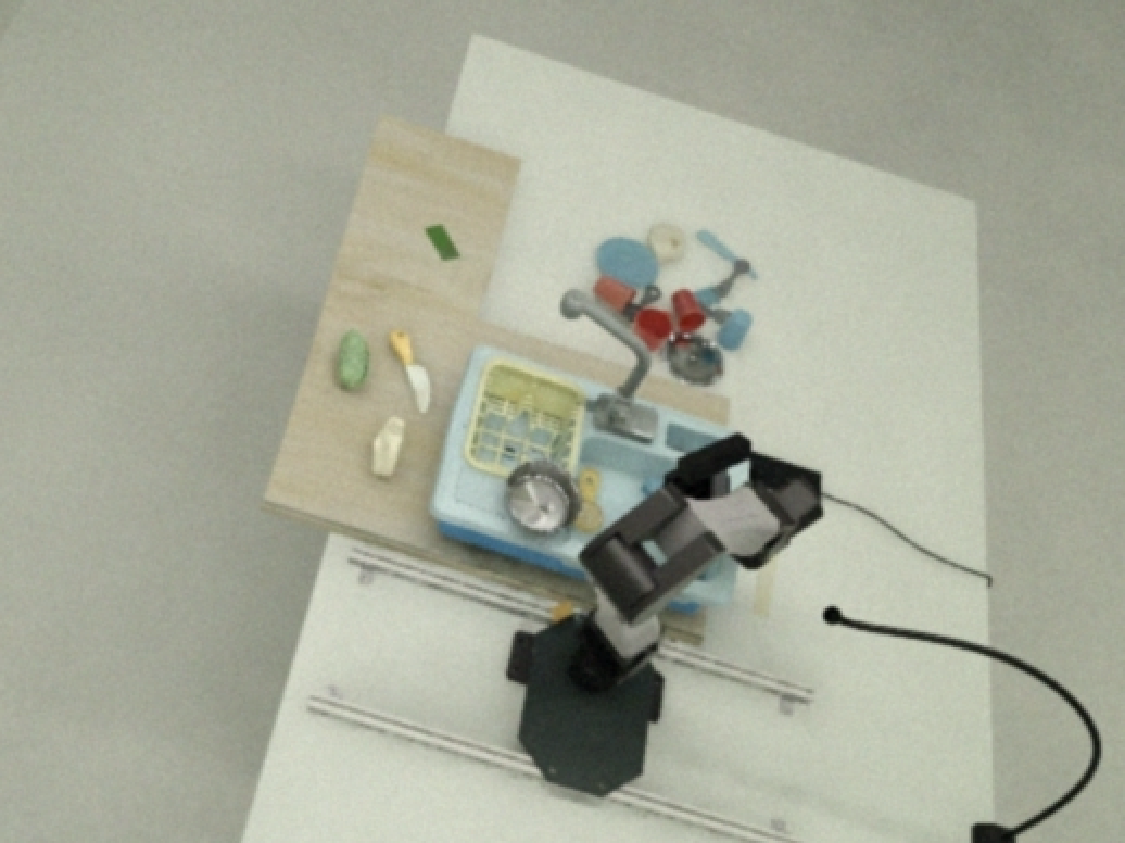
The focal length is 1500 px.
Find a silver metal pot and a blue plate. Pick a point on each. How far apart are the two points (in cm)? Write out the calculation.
Silver metal pot: pixel (537, 494), depth ≈ 187.5 cm
Blue plate: pixel (624, 255), depth ≈ 228.8 cm
Offset across the image ≈ 38.4 cm
Depth offset = 228.8 − 187.5 = 41.3 cm
Total distance = √(offset across the image² + depth offset²) = √(38.4² + 41.3²) = 56.4 cm
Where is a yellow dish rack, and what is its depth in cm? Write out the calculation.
Location: (537, 396)
Edge pixels: (471, 410), (579, 436)
Size in the image = √((579 − 471)² + (436 − 410)²) = 111 px
Real size ≈ 14.5 cm
Depth = focal length × real size ÷ size in the image = 1500 × 14.5 ÷ 111 = 195.9 cm
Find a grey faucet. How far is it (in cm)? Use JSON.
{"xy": [626, 418], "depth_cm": 192.0}
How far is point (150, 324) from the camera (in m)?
2.920
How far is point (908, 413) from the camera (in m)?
2.252
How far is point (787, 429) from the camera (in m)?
2.177
